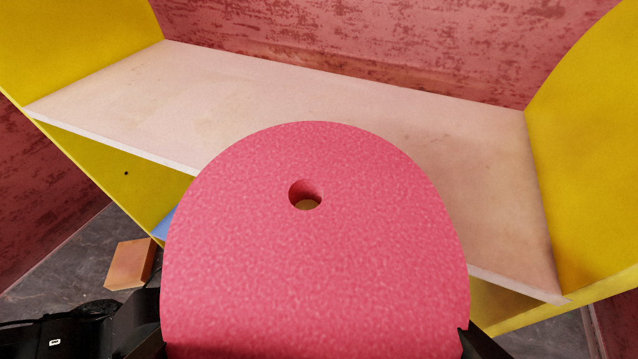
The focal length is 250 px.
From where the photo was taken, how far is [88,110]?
261mm

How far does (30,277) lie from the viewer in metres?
0.553

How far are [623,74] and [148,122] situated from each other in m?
0.362

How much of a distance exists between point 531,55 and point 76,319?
2.098 feet

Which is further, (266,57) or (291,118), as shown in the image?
(266,57)

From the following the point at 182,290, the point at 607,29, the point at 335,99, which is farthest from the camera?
the point at 335,99

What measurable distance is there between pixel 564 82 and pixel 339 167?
0.236 meters

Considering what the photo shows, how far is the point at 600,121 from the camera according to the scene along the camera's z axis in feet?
0.512

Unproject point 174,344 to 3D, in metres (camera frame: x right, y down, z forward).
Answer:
(-0.040, 0.046, 0.070)

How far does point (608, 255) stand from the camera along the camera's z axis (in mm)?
125

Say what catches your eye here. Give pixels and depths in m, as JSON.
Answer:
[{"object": "salmon-pink cleaning sponge", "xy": [129, 260], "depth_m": 0.547}]

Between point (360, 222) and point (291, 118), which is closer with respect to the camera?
point (360, 222)

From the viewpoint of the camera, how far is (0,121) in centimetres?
49.4

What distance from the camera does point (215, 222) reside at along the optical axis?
86 millimetres

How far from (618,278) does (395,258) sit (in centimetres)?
12.5

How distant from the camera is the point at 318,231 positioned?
0.279 ft

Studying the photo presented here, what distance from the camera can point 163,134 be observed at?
23.7cm

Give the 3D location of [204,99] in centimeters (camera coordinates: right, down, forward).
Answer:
(-12.5, -8.7, 27.6)
